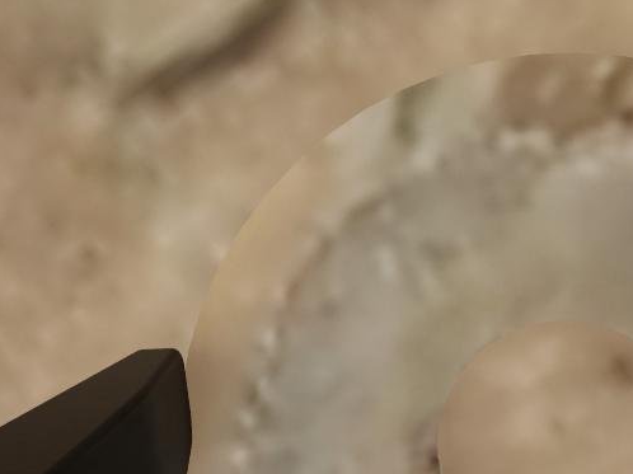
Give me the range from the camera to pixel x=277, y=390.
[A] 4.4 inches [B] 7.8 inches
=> A
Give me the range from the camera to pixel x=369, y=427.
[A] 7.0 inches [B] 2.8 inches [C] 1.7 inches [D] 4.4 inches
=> D
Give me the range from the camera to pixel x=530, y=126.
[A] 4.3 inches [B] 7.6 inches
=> A
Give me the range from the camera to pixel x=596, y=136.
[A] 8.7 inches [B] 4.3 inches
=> B
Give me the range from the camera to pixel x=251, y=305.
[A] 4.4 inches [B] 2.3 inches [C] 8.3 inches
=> A
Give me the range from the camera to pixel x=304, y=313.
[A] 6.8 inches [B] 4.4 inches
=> B
